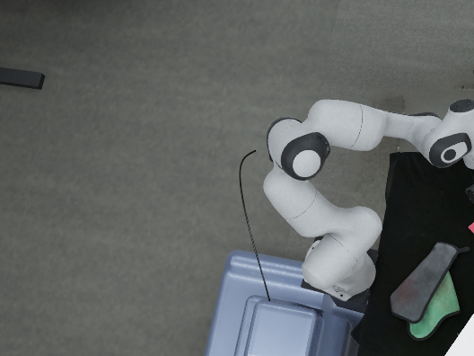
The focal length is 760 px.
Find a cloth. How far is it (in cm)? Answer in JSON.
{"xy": [413, 295], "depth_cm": 229.2}
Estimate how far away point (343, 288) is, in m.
2.253
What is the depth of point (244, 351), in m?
2.360
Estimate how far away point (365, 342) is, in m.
2.313
